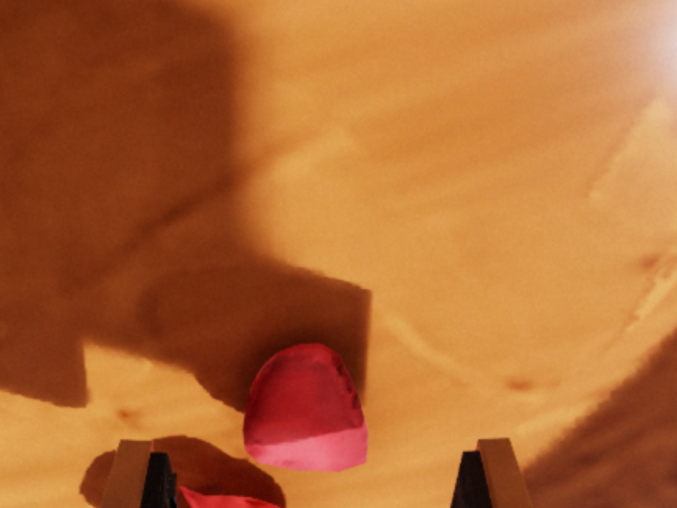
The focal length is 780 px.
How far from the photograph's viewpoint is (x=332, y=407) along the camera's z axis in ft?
0.381

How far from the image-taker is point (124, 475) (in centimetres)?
8.8

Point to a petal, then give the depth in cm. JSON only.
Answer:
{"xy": [296, 422], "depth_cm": 11.3}

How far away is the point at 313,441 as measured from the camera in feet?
0.386

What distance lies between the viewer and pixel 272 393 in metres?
0.107

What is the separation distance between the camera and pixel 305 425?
4.50 inches

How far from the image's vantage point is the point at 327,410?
0.116m
